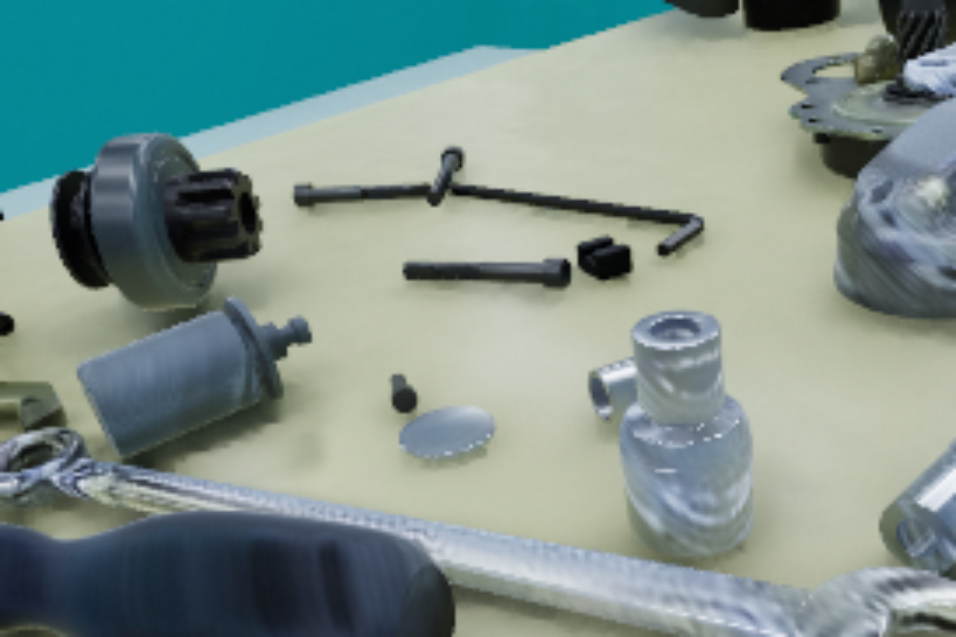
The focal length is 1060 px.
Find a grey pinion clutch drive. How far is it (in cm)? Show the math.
Location: (159, 211)
Edge pixels: (59, 177), (229, 262)
Size in the image = √((229 − 59)² + (262 − 177)²) = 190 px
Actual size ≈ 5.1 cm
Depth = focal length × actual size ÷ size in the image = 1060 × 5.1 ÷ 190 = 28.5 cm
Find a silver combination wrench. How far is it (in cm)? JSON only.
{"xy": [852, 628], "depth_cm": 15.2}
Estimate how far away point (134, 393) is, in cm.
22.4
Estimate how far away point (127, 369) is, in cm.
22.5
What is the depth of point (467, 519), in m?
0.20
